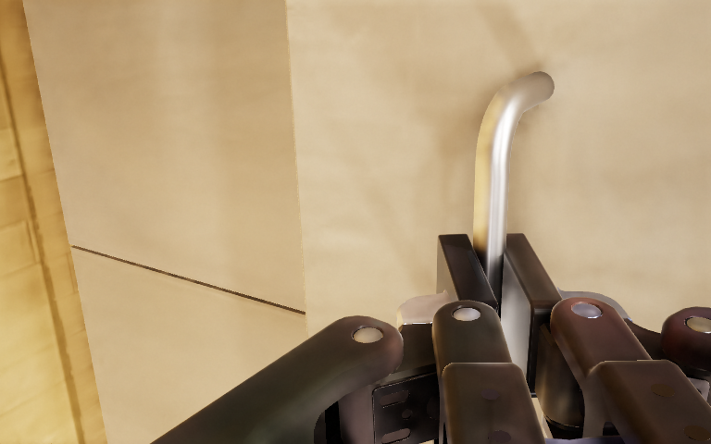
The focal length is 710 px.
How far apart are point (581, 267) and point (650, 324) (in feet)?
0.068

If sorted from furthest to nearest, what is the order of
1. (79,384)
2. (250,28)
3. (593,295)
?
(79,384), (250,28), (593,295)

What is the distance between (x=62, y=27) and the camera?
2.286 feet

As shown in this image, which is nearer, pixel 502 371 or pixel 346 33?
pixel 502 371

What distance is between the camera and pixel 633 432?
0.298ft

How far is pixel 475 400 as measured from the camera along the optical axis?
0.311ft

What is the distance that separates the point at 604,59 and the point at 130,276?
0.685 metres

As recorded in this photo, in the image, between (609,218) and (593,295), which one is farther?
(609,218)

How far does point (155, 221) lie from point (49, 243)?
0.862 ft

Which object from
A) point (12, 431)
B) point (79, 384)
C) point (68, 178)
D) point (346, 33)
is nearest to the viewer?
point (346, 33)

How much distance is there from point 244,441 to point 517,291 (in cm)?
7.1

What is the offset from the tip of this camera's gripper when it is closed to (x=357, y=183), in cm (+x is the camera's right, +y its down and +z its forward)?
(-3.0, -2.3, 3.5)

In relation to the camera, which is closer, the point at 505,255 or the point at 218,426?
the point at 218,426

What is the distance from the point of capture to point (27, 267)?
2.872 feet

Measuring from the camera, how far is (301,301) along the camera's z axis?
0.633 m

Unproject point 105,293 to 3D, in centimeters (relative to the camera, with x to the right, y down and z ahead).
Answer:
(-28.6, 8.2, 80.5)

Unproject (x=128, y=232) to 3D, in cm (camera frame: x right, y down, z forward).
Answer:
(-23.9, 1.1, 74.3)

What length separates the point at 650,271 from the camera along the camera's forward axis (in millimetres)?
167

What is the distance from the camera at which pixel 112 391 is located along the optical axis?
2.834 feet

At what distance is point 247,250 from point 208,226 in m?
0.049

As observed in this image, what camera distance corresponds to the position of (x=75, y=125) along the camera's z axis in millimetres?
735

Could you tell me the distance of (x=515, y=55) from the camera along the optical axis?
16.9cm

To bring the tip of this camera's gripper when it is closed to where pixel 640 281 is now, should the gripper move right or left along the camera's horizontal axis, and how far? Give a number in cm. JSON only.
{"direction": "right", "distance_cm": 3.8}

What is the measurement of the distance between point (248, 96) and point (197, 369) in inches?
12.53

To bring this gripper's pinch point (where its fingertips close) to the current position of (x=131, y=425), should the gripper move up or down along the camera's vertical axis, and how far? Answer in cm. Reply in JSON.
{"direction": "down", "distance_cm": 23.7}

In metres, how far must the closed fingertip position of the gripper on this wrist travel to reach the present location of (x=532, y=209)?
0.022

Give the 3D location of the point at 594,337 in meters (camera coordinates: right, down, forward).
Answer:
(0.039, 0.019, 0.116)
